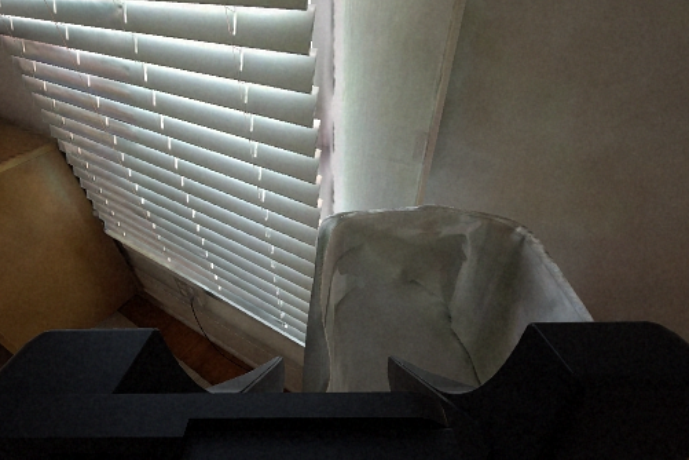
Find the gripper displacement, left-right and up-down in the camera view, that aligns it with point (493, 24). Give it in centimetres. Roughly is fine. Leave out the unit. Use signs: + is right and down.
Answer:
(+17, -14)
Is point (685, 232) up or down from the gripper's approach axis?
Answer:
down
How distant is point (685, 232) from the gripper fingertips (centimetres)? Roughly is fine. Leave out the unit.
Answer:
45
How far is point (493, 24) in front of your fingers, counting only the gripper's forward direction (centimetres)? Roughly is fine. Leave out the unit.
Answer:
31
